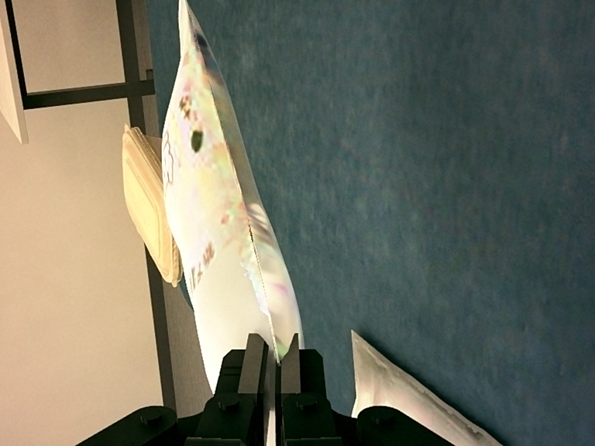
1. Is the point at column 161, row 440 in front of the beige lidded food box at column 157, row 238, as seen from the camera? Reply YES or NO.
YES
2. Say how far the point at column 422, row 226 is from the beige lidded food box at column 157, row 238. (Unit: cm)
42.4 cm
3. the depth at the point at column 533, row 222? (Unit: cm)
36.9 cm
